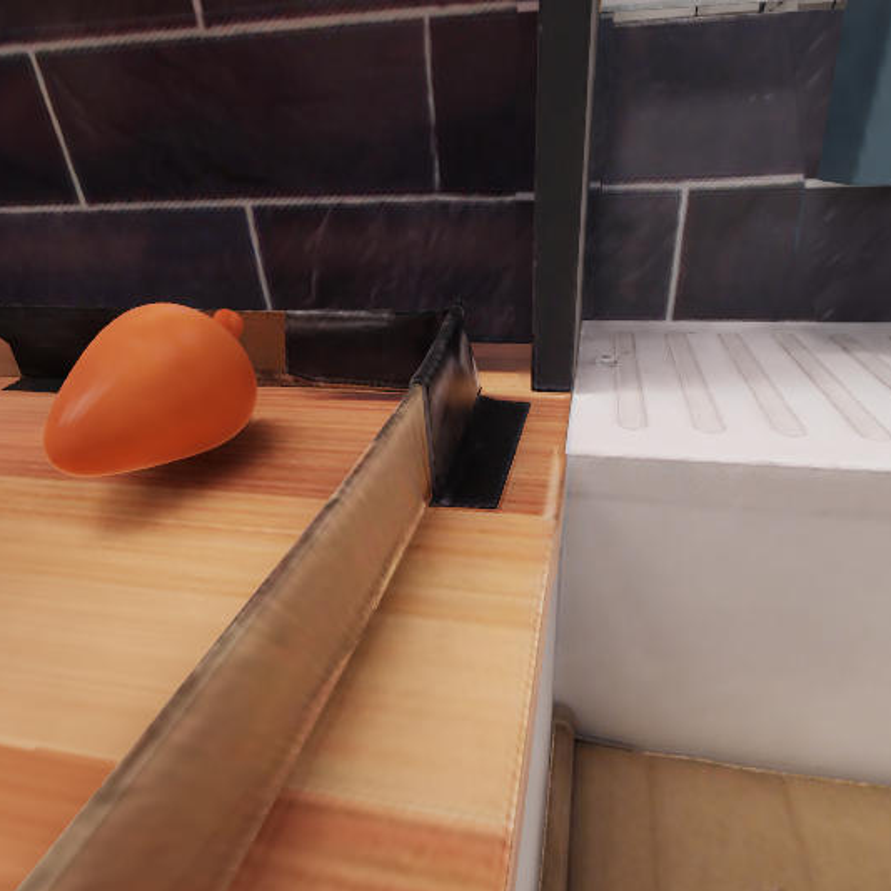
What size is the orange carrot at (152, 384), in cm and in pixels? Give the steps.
Real size ≈ 3.9 cm
Opposite edges: (50, 408), (251, 362)
Size in pixels = √((251 − 50)² + (408 − 362)²) = 206 px
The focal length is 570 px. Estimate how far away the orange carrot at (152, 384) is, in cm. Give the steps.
Depth = focal length × real size ÷ size in pixels = 570 × 3.9 ÷ 206 = 10.8 cm
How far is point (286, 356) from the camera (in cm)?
16.7
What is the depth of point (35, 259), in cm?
22.3
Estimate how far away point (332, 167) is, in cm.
18.5
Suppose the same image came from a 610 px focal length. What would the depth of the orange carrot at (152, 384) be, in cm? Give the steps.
Depth = focal length × real size ÷ size in pixels = 610 × 3.9 ÷ 206 = 11.5 cm
